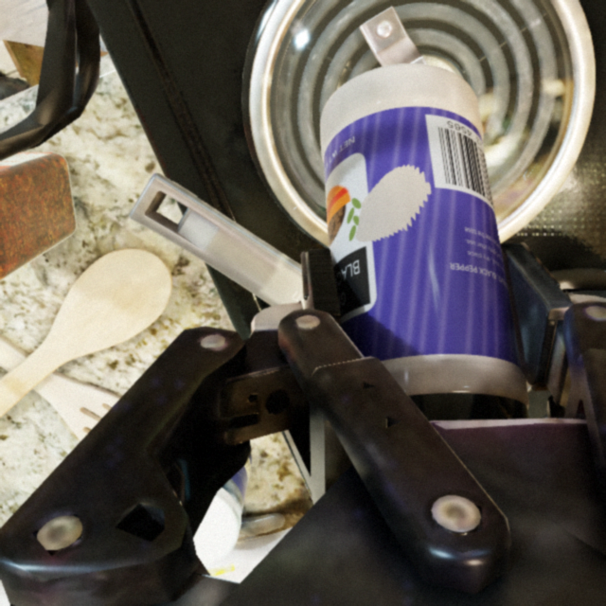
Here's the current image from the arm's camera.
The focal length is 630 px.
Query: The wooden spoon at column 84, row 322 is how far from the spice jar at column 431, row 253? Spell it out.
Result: thirty-six centimetres
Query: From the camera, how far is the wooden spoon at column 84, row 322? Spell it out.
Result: forty-five centimetres
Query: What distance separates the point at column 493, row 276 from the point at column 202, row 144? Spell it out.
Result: twenty-five centimetres
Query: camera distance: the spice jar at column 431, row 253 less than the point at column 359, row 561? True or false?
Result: false
